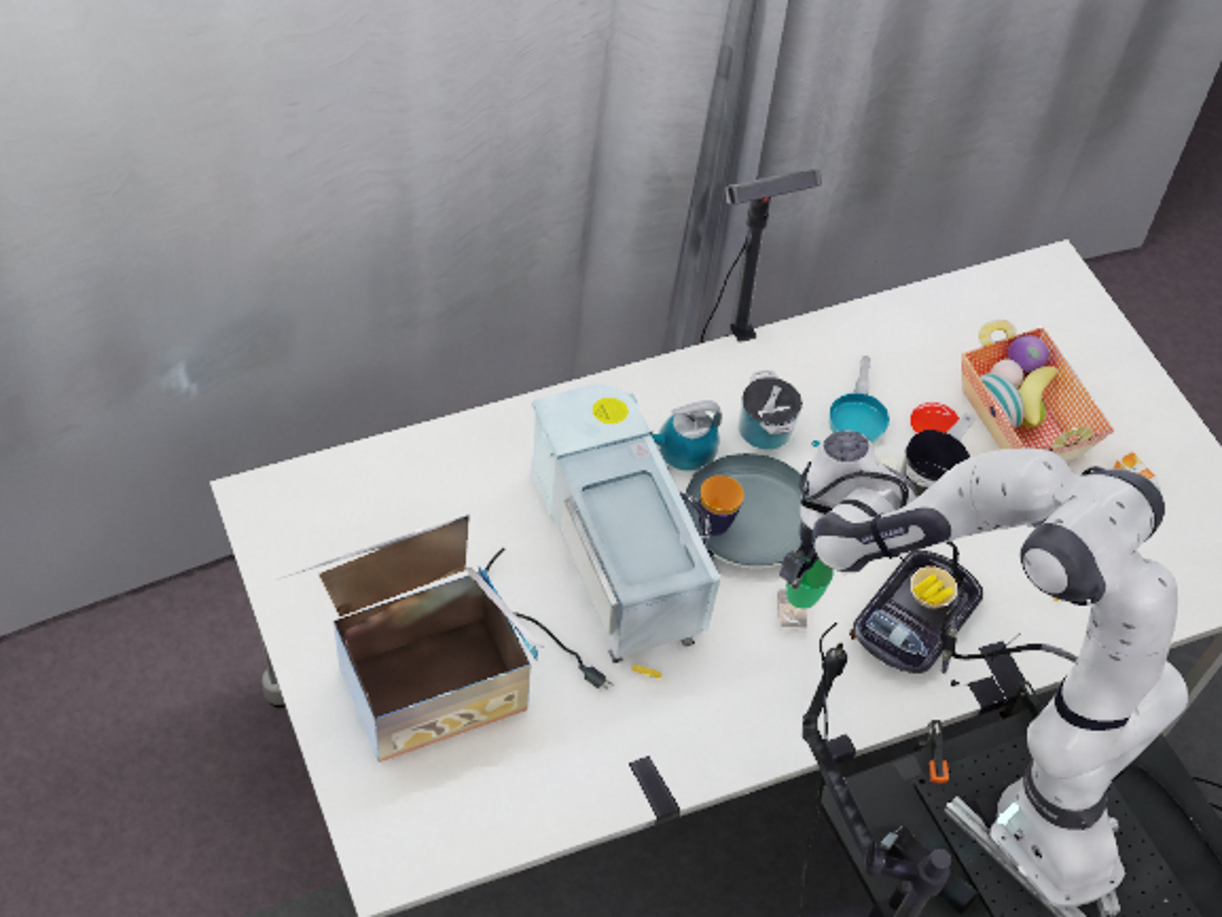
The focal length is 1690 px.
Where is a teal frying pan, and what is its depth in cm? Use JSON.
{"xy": [854, 414], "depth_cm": 325.6}
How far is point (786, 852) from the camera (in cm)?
362.6
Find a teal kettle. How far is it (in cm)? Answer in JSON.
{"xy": [678, 445], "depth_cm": 314.2}
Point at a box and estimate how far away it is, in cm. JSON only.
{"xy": [418, 666], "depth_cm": 295.9}
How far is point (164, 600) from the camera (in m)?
3.941
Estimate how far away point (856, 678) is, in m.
2.956
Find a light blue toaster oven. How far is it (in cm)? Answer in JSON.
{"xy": [676, 579], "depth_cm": 281.6}
